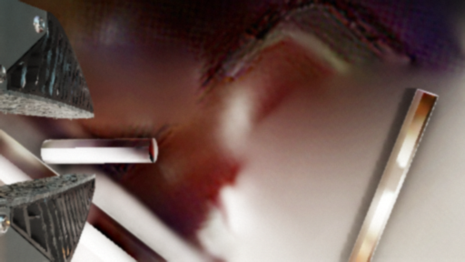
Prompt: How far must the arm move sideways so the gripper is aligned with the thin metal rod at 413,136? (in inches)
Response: right: 4.8 inches

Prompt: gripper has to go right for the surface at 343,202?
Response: yep

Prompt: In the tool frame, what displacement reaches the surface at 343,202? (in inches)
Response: right: 3.8 inches / down: 0.9 inches / forward: 1.1 inches

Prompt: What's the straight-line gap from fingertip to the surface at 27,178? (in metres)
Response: 0.033 metres

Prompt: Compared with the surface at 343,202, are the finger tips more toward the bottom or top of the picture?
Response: top

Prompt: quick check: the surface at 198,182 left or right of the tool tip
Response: right

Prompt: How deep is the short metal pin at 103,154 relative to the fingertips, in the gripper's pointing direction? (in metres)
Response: 0.013 metres

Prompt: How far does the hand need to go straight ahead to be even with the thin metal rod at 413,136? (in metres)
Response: 0.014 metres

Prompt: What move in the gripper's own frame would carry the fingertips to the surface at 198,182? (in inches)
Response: right: 1.5 inches / down: 0.6 inches / forward: 1.1 inches

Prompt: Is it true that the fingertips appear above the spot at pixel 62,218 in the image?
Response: yep

